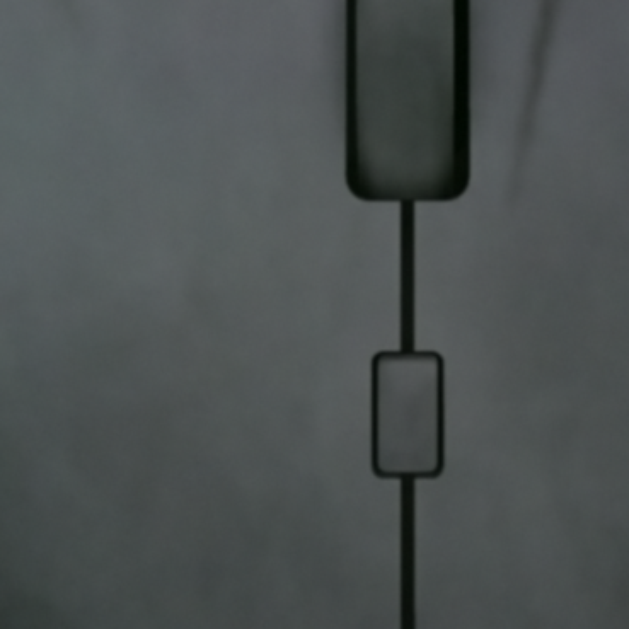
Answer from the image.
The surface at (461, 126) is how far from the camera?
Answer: ~3.4 inches.
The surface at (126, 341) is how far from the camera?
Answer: ~2.6 inches.
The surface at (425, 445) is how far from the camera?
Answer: ~2.5 inches.
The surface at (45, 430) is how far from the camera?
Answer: ~2.7 inches.
